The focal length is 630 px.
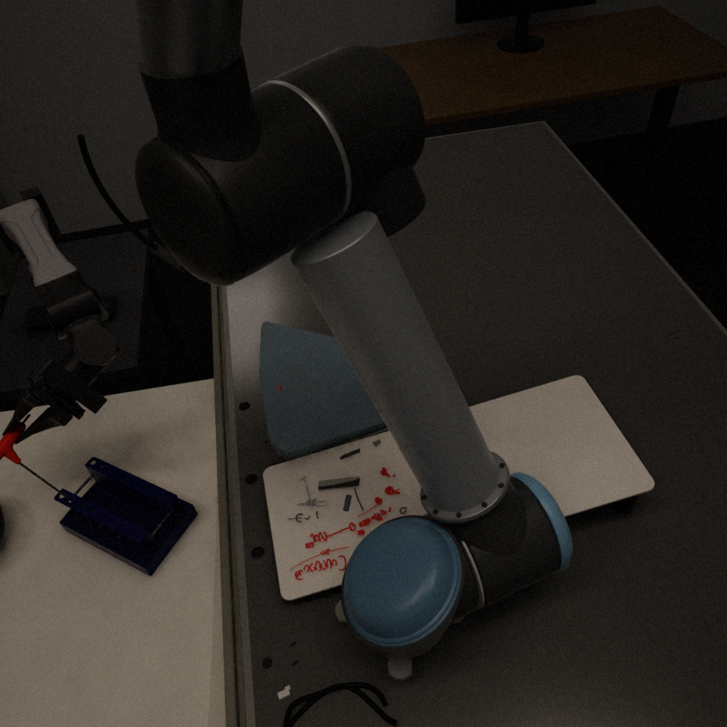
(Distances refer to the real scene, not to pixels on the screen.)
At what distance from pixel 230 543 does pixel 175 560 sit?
0.10 m

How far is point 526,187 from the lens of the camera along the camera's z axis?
4.335 feet

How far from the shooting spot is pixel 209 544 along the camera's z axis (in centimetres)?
102.2

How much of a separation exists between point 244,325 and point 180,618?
477mm

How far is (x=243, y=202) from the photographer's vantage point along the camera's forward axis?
41.7 centimetres

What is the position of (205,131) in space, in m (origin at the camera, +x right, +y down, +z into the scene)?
(-0.101, -0.148, 0.401)

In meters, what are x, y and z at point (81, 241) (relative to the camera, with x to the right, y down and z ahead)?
(-0.749, -0.323, 1.668)

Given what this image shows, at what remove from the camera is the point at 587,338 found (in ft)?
3.31

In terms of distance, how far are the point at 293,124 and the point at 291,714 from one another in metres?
0.58

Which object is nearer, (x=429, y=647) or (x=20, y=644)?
(x=429, y=647)

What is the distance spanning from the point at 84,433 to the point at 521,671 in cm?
90.4

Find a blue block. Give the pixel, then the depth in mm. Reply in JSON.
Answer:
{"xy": [114, 493], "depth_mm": 1067}

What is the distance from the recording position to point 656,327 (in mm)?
1013

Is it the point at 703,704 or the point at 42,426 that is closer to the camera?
the point at 703,704

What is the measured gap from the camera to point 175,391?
4.149 feet

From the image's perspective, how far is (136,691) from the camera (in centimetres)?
87.4

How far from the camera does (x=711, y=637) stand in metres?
0.69

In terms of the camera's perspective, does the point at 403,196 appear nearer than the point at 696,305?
Yes
